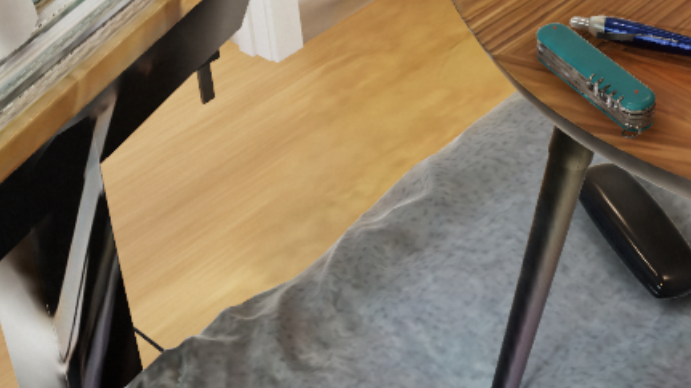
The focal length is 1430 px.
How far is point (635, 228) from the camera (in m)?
1.307
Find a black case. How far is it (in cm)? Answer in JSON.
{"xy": [605, 194], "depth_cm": 133.2}
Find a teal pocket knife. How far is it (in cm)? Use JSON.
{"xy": [613, 84], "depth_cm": 72.1}
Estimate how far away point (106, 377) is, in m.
1.298
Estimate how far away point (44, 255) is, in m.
1.173
